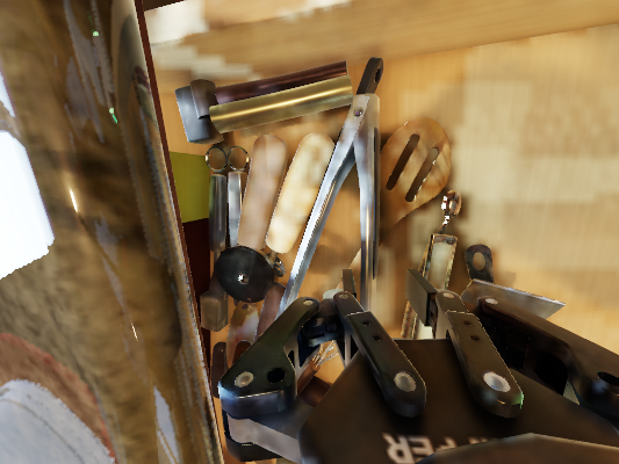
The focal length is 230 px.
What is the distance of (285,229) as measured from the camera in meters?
0.207

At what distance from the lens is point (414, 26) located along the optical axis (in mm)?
126

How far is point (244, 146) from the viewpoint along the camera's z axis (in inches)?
8.53

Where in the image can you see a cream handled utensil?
(299, 175)

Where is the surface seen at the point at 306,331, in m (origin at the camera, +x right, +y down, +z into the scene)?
(-0.001, 0.050, 0.114)

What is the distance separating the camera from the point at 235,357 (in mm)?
255

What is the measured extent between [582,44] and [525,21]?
0.047 meters

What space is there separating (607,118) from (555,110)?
1.20 inches

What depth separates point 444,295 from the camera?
0.365ft

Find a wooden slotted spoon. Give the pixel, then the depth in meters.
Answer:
(388, 207), 0.177 meters

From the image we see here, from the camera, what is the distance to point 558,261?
0.157 m

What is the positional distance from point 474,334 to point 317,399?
220mm

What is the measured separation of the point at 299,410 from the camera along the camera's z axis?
0.069m

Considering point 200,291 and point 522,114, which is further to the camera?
point 200,291

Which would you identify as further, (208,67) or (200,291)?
(200,291)

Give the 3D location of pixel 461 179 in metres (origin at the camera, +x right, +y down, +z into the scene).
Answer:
(0.119, -0.041, 0.165)

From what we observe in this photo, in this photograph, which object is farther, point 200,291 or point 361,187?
point 200,291

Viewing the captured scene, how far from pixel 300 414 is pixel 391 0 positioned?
180 mm

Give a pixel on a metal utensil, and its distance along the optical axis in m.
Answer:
(235, 196), 0.218 m

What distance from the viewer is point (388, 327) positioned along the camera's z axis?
21.2 centimetres
